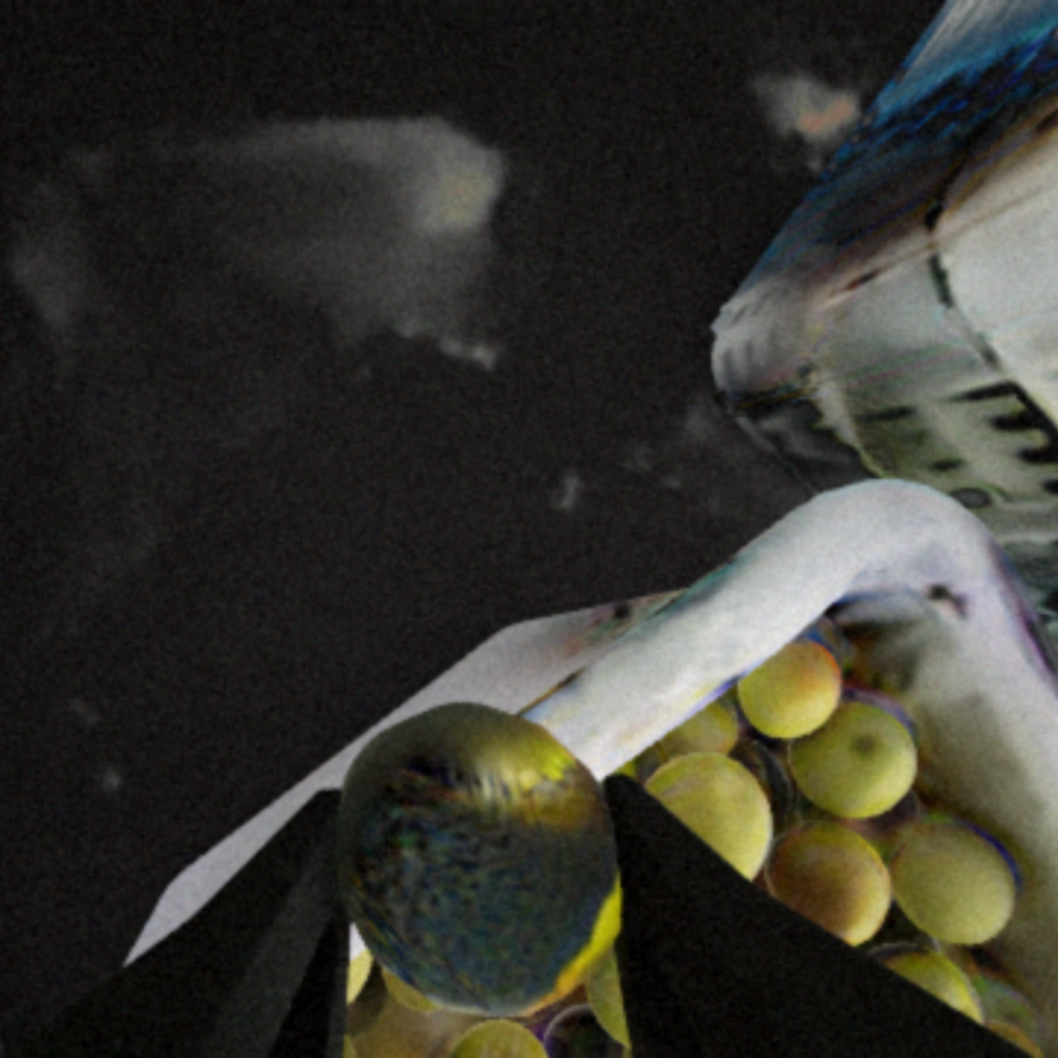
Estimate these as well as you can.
I'd like to know the width of the fruit at pixel [465, 806].

Approximately 1.2 inches.

